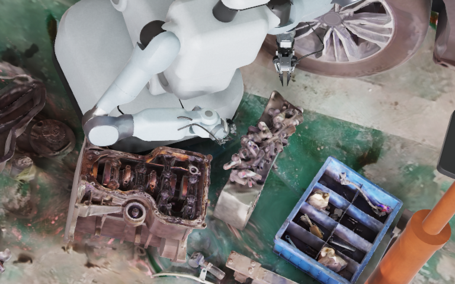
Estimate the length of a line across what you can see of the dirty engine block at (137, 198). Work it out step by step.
Actual size: about 44.8 cm
Edges: (72, 186), (206, 211)
Size in pixels = sqrt((206 - 72)^2 + (211 - 186)^2) = 136 px
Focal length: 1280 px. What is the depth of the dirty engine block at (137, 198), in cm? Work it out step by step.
Depth = focal length * actual size / size in pixels = 1280 * 44.8 / 136 = 421.6 cm
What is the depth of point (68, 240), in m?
4.278
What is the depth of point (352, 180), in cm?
471.0
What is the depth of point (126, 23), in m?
4.509
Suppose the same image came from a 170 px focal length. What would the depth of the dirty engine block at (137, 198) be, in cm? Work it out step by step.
Depth = focal length * actual size / size in pixels = 170 * 44.8 / 136 = 56.0 cm
